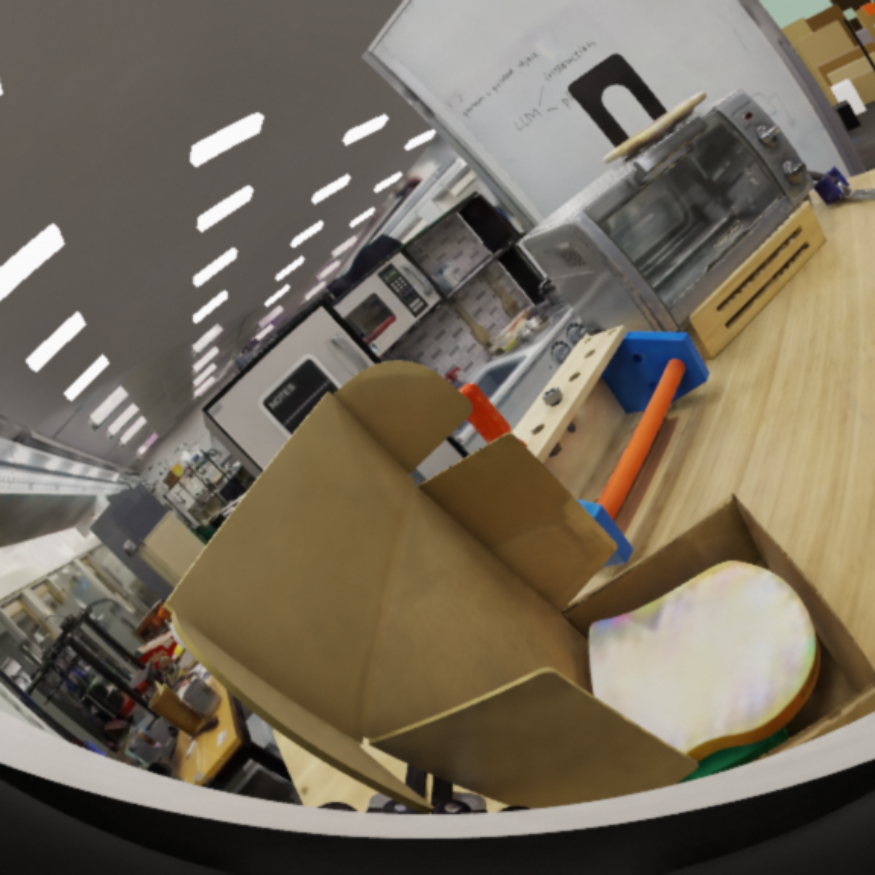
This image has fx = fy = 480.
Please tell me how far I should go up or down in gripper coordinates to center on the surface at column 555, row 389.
22.5 cm up

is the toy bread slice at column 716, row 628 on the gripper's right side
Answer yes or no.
yes

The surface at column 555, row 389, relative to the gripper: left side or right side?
right

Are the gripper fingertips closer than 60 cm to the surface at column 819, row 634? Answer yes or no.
yes

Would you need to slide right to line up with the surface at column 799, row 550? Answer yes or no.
yes

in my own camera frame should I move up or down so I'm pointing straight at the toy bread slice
up

